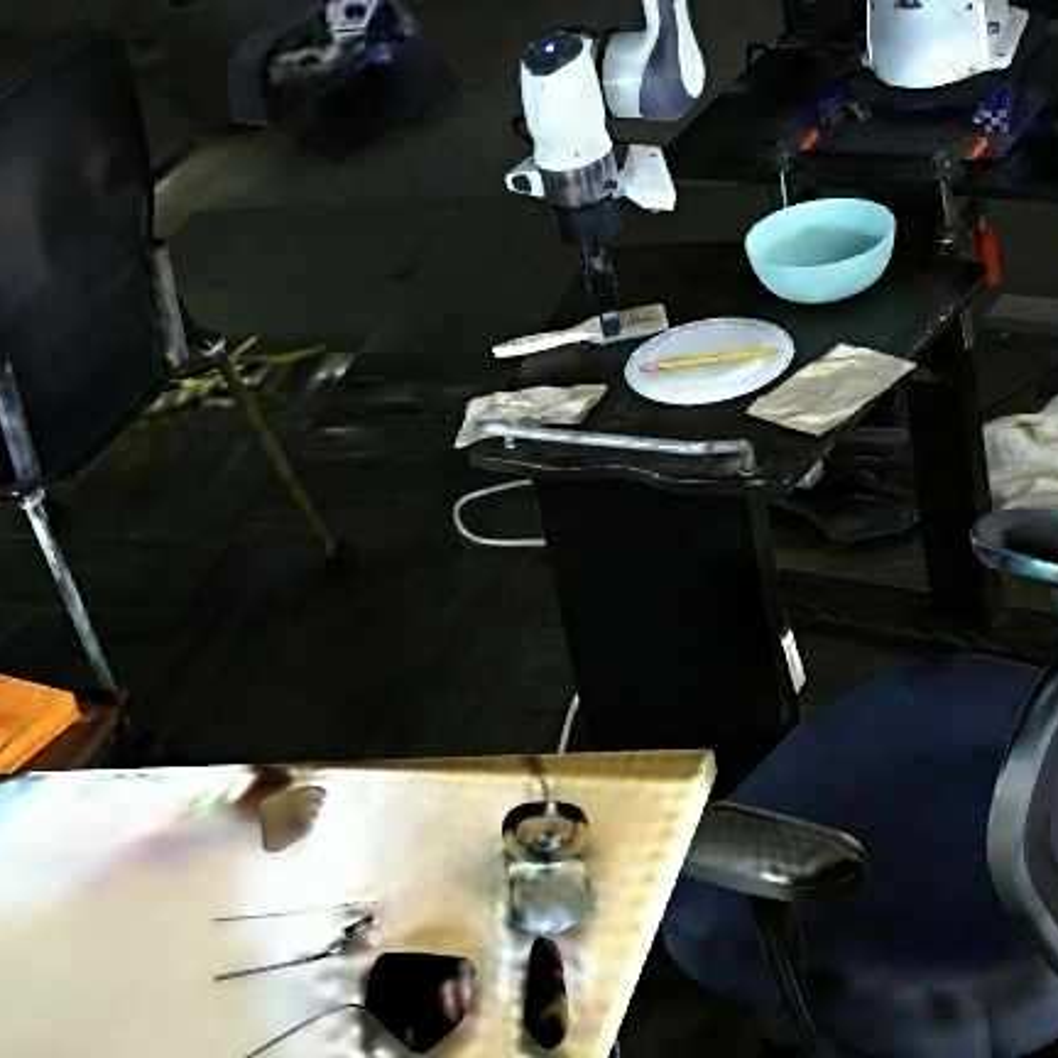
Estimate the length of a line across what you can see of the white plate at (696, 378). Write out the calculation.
Physical size ≈ 19.0 cm
Edge pixels: (627, 361), (790, 361)
Size in pixels = 790 − 627 = 163 px
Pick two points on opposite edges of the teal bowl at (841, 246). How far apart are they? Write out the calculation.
Physical size ≈ 17.2 cm
Edge pixels: (746, 251), (891, 251)
Size in pixels = 891 − 746 = 145 px
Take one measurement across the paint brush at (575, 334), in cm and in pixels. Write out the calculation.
Physical size ≈ 20.4 cm
Edge pixels: (494, 352), (665, 316)
Size in pixels = √((665 − 494)² + (352 − 316)²) = 175 px
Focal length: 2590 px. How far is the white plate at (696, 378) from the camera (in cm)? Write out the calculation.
Distance from the camera = focal length × physical size ÷ size in pixels = 2590 × 19.0 ÷ 163 = 301.9 cm
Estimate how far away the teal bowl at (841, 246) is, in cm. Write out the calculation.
Distance from the camera = focal length × physical size ÷ size in pixels = 2590 × 17.2 ÷ 145 = 307.2 cm
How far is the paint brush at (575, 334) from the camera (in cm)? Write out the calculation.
Distance from the camera = focal length × physical size ÷ size in pixels = 2590 × 20.4 ÷ 175 = 301.9 cm
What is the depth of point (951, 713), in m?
2.697
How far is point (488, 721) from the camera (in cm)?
367.3
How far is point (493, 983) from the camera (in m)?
2.104
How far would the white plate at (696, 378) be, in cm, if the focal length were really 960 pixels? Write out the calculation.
Distance from the camera = focal length × physical size ÷ size in pixels = 960 × 19.0 ÷ 163 = 111.9 cm
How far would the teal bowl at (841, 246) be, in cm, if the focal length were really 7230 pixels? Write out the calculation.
Distance from the camera = focal length × physical size ÷ size in pixels = 7230 × 17.2 ÷ 145 = 857.6 cm
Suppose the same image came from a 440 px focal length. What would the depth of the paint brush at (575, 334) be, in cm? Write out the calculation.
Distance from the camera = focal length × physical size ÷ size in pixels = 440 × 20.4 ÷ 175 = 51.3 cm
